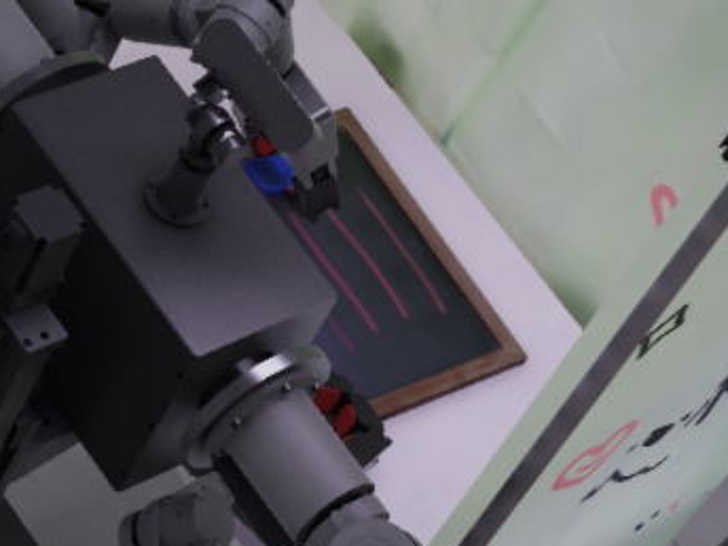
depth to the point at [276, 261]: 2.94 m.
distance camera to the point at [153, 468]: 3.02 m.
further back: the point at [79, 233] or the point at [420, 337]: The point at [420, 337].
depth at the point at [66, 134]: 2.94 m.
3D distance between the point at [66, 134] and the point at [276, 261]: 0.23 m.
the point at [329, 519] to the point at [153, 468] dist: 0.23 m.
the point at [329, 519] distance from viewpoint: 2.87 m.
